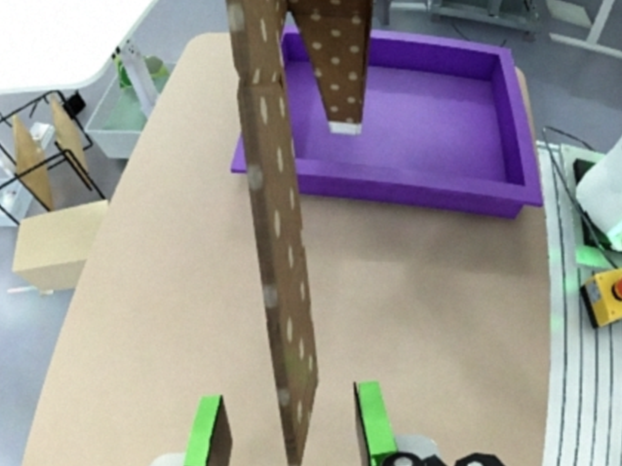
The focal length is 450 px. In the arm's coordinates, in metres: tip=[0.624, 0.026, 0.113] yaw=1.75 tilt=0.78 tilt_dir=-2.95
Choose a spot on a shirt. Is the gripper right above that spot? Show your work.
Shirt: pixel (326, 6)
Spot straight below the gripper: (293, 417)
Offset right in the picture ≈ 0.057 m
Offset up in the picture ≈ 0.327 m
Picture right, in the arm's axes = (cos(yaw), sin(yaw)) = (cos(1.75), sin(1.75)) = (-0.178, 0.984)
Picture up, in the arm's axes = (-sin(yaw), cos(yaw)) = (-0.984, -0.178)
Move = offset right × picture right + offset up × picture up = 0.057 × (-0.178, 0.984) + 0.327 × (-0.984, -0.178) = (-0.332, -0.002) m
New position = tip + move = (0.624, 0.026) + (-0.332, -0.002) = (0.292, 0.024) m
Distance to move = √((-0.332)² + (-0.002)²) = 0.332 m
Lined up (within 0.02 m)? 0.332 ≥ 0.02, so no
